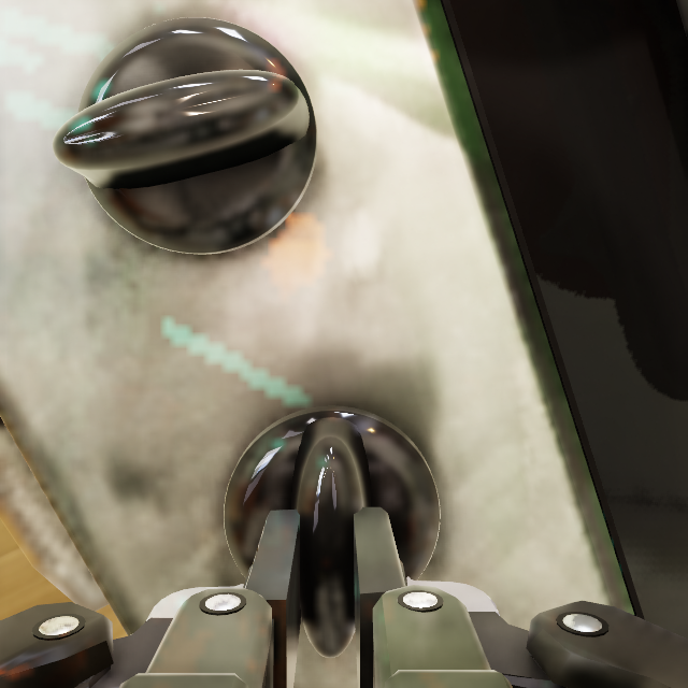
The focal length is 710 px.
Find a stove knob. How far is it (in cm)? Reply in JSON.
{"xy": [213, 144], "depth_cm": 12.2}
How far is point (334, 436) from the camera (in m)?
0.133
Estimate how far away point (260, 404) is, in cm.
15.3
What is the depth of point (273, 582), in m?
0.102
